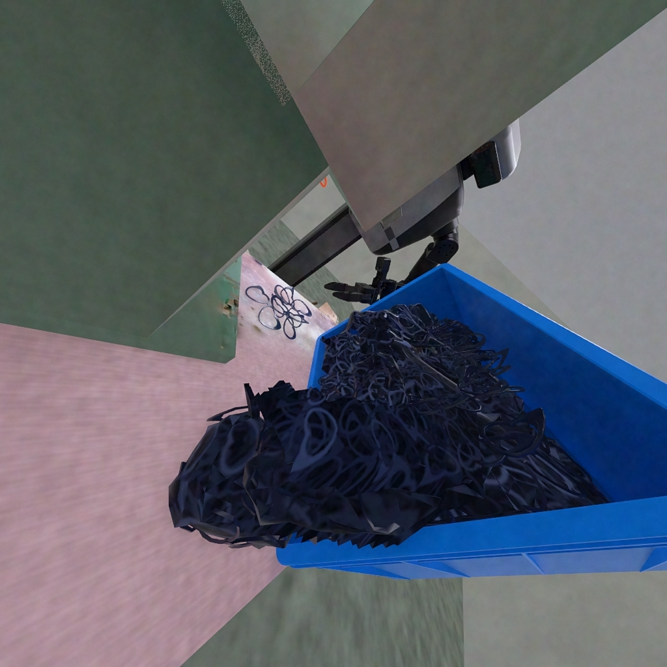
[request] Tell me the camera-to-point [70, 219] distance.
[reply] 133 millimeters
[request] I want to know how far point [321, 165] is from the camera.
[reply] 146 millimeters
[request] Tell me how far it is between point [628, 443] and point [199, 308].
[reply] 603 millimeters
